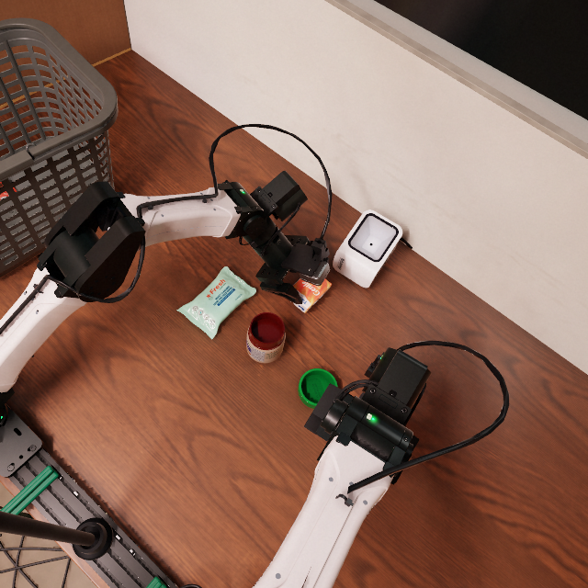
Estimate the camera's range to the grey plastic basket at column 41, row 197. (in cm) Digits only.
86.6

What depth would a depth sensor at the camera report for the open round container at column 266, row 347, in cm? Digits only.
88.8

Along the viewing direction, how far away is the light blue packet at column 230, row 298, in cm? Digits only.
97.3

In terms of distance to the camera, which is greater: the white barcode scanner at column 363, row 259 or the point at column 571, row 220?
white barcode scanner at column 363, row 259

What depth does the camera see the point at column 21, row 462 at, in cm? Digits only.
79.8

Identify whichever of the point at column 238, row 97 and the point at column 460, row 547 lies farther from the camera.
point at column 238, row 97

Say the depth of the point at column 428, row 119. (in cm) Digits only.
87.1

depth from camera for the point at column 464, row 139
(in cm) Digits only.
85.0

